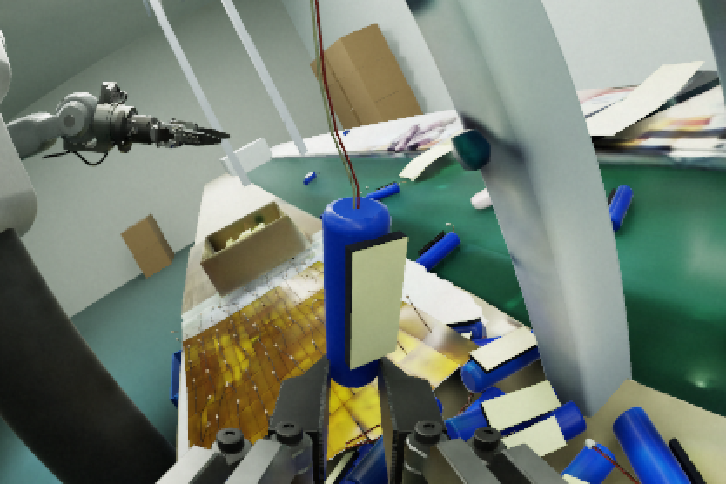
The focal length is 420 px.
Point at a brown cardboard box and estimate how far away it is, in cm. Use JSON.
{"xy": [242, 260], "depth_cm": 62.0}
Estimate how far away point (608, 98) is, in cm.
65.1
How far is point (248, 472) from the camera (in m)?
0.06
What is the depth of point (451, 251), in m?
0.49
